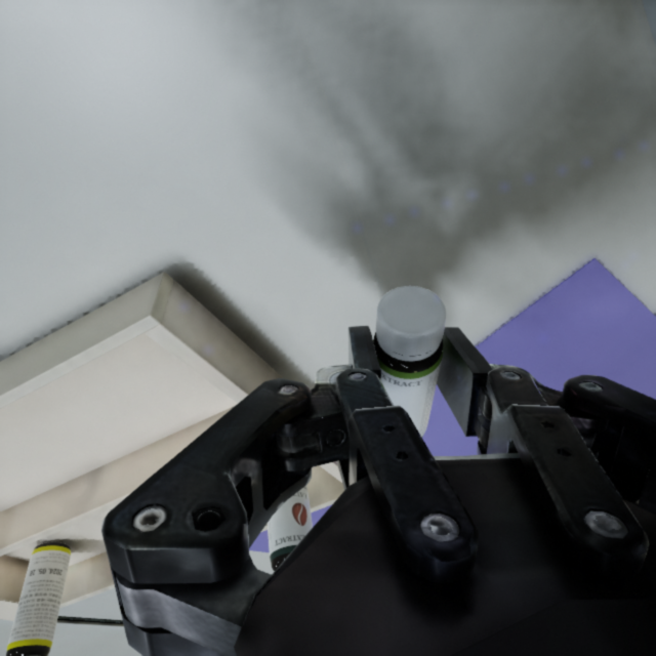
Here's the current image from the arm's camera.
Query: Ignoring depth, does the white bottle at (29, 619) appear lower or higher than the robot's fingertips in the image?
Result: lower
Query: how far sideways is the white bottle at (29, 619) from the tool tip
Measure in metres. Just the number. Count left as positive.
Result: 0.204
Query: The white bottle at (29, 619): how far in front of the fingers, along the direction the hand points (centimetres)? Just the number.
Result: 4.9
